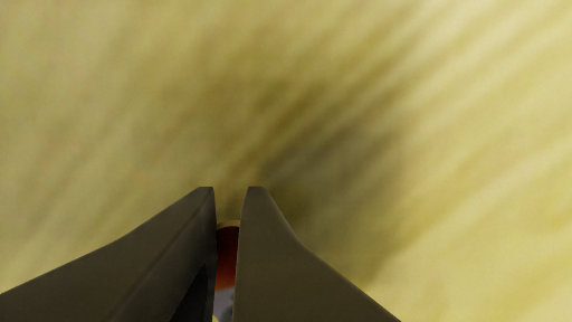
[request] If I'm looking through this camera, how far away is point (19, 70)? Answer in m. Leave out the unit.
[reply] 0.110
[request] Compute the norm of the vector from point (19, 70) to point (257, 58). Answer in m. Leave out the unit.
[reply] 0.045
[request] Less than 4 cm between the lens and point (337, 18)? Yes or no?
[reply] no
